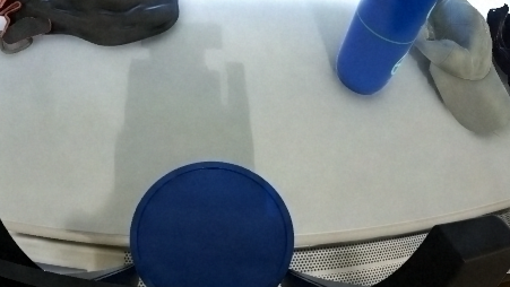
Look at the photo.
1. Forward distance along the approach axis, fingertips to the light grey hat at [454, 70]? Measure in cm. Format: JSON
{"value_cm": 24.6}
2. For the fingers to point straight at the light grey hat at [454, 70], how much horizontal and vertical travel is needed? Measure in cm. Format: JSON Count right and up as positive.
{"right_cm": 31.9, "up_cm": 4.6}
